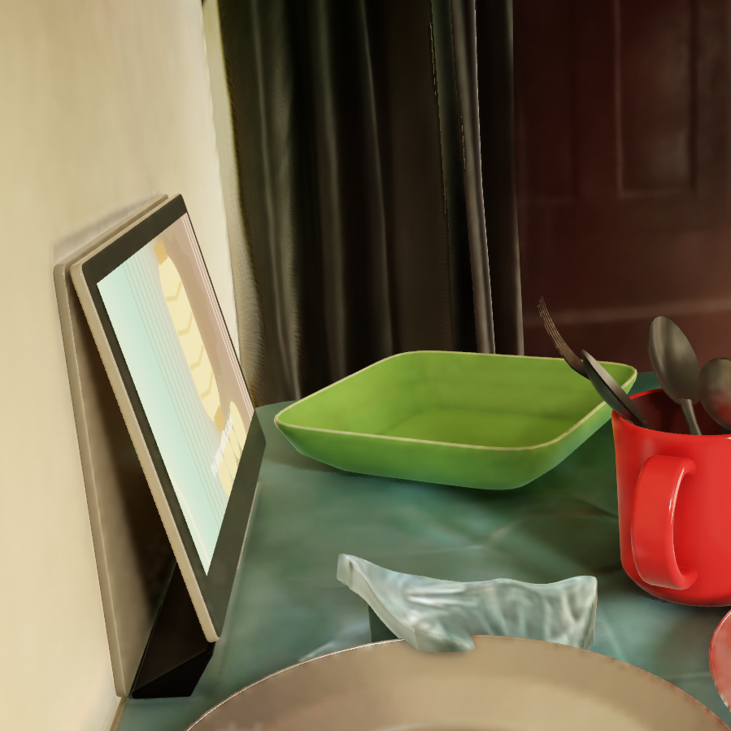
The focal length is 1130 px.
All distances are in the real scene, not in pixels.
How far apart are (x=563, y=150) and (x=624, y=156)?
69 millimetres

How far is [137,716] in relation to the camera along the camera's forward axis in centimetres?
49.4

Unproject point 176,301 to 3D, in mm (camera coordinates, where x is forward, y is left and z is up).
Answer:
(607, 102, 35)

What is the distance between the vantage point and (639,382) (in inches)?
36.83

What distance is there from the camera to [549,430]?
2.680 ft

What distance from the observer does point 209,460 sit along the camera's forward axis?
575 millimetres

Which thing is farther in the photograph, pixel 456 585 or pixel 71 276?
pixel 456 585

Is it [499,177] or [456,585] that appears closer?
[456,585]

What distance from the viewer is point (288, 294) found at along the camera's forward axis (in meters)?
1.142

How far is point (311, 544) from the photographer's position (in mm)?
661

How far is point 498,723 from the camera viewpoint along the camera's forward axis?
45.9cm

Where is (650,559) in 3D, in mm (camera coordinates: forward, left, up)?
(506, -128, -87)

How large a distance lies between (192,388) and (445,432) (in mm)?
289

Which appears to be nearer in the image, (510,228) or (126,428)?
(126,428)

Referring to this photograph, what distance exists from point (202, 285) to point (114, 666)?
0.265 m

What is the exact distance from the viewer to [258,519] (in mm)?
705

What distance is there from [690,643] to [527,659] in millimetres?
89

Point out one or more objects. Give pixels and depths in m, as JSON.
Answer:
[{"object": "black tablet", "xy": [166, 400], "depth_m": 0.524}, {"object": "metal spoon", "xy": [727, 382], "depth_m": 0.494}, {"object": "green square tray", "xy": [546, 406], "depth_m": 0.855}]
